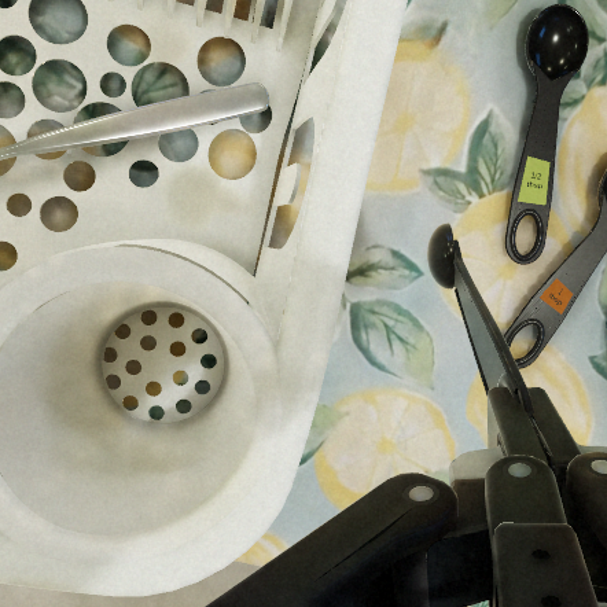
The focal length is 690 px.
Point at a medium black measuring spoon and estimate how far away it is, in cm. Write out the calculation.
Location: (547, 59)
Opposite edges: (520, 263), (563, 4)
Size in pixels = √((563 - 520)² + (263 - 4)²) = 263 px
Physical size ≈ 13.7 cm
Depth = focal length × physical size / size in pixels = 690 × 13.7 / 263 = 35.9 cm
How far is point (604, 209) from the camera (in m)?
0.373
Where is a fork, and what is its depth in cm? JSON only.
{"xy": [203, 114], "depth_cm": 33.2}
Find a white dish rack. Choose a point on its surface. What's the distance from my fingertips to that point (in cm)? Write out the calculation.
Where the fingertips would meet: pixel (514, 422), depth ≈ 16.9 cm
White dish rack: pixel (52, 430), depth ≈ 29.0 cm
Forward = object depth - fingertip depth = 29.0 - 16.9 = 12.1 cm
Right of the fingertips ≈ -17.2 cm
Down from the fingertips ≈ 2.2 cm
Total distance = √(forward² + right² + down²) = √(12.1² + (-17.2)² + 2.2²) = 21.1 cm
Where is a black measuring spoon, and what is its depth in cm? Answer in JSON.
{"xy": [474, 306], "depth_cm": 20.6}
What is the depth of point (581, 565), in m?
0.091
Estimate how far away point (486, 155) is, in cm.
37.4
